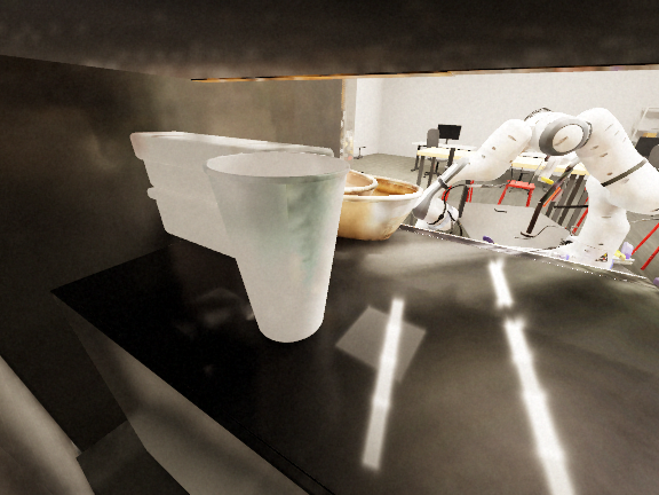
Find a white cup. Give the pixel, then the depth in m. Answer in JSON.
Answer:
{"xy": [298, 210], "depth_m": 0.138}

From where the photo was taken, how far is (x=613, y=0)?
0.217ft

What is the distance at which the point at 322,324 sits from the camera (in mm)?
217

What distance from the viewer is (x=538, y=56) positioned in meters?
0.13

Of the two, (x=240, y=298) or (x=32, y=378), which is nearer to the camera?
(x=240, y=298)

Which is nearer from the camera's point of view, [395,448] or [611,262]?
[395,448]

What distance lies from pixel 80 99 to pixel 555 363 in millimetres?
563

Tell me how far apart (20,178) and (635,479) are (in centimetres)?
57.9

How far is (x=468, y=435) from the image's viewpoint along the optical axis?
139 millimetres

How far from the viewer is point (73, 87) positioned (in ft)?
1.08

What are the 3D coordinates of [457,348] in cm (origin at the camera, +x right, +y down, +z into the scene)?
(10.1, 7.9, 19.2)

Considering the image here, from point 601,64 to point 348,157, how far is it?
27.28 inches

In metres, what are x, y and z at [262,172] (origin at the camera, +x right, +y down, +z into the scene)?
(-0.049, -0.057, 0.200)

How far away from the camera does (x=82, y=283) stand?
272mm

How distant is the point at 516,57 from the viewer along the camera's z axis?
0.13m

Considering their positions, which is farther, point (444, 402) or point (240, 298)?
point (240, 298)

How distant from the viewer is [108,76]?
348 mm

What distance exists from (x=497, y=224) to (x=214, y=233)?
5.156 feet
